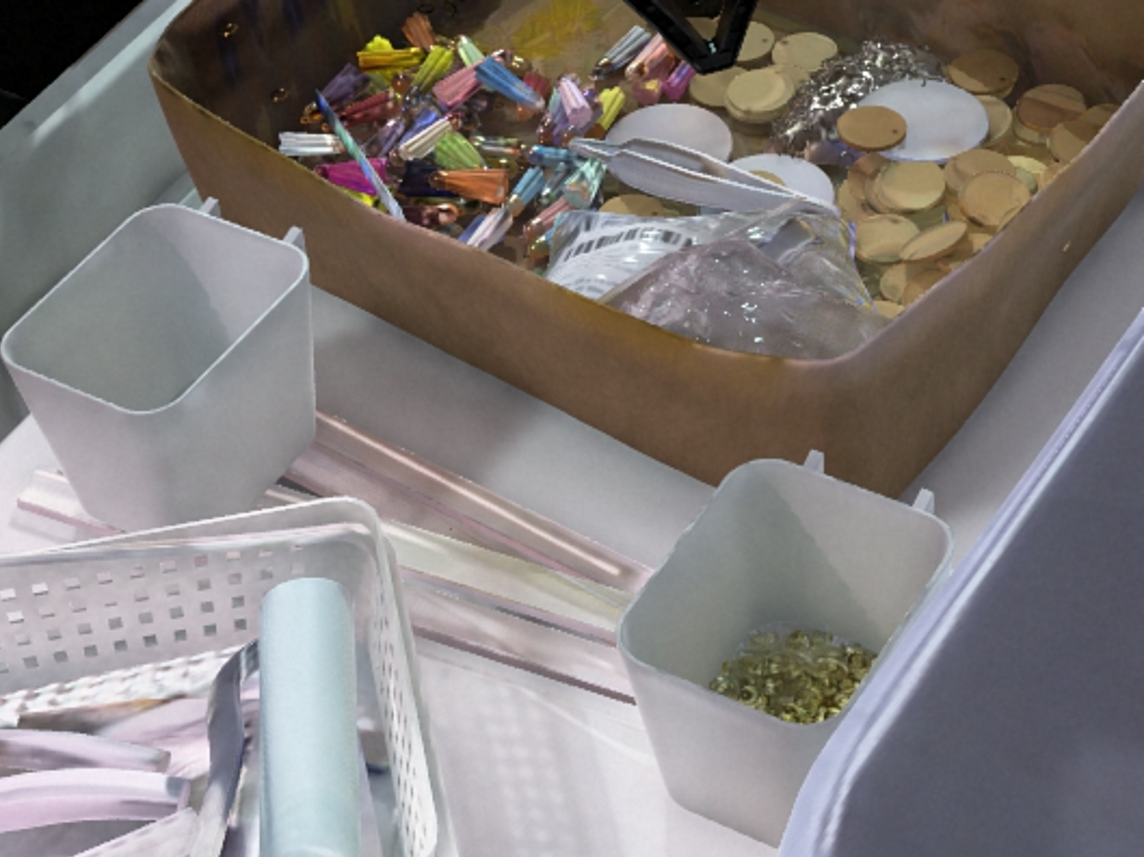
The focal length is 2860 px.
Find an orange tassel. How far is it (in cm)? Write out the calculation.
Position in the image: (466, 185)
Edges: (433, 187), (507, 187)
Span in pixels = 507 − 433 = 74 px
Actual span ≈ 3.0 cm
Depth = focal length × actual span / span in pixels = 2860 × 3.0 / 74 = 115.9 cm
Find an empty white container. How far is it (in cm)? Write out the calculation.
Position in the image: (139, 360)
Edges: (19, 389), (313, 340)
Span in pixels = √((313 − 19)² + (389 − 340)²) = 298 px
Actual span ≈ 10.4 cm
Depth = focal length × actual span / span in pixels = 2860 × 10.4 / 298 = 99.8 cm
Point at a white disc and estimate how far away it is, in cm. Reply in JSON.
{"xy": [952, 128], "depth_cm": 110.2}
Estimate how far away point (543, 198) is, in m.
1.12
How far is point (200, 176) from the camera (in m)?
1.12
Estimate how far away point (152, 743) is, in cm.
94.7
